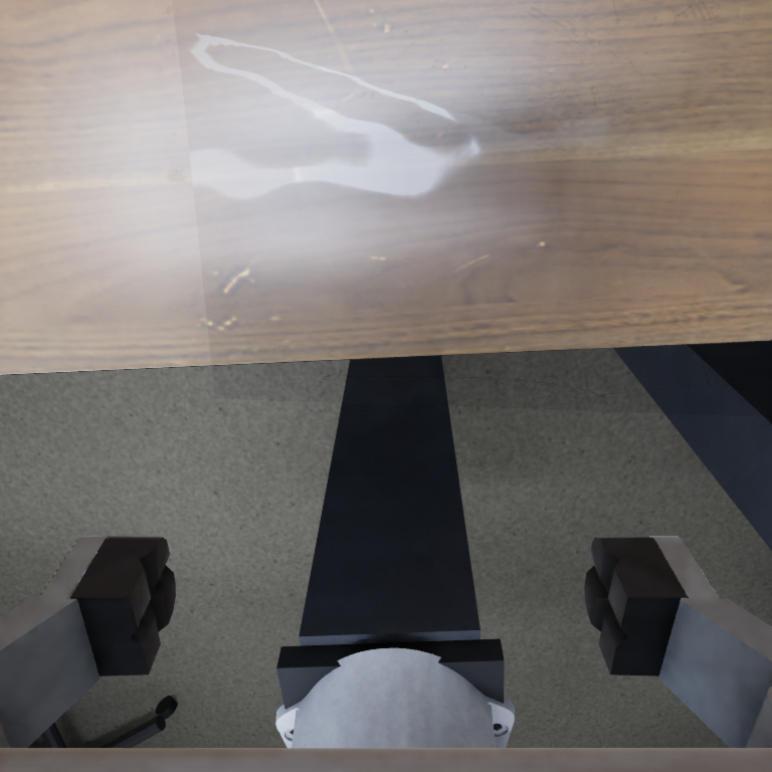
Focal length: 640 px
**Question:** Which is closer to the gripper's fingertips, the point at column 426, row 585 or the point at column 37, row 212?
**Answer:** The point at column 37, row 212.

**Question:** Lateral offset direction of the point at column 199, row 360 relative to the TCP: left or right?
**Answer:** Left.

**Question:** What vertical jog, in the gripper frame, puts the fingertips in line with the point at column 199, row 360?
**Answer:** Down by 78 mm.

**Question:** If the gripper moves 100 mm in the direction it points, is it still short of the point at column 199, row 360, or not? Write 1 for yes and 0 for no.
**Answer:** 1

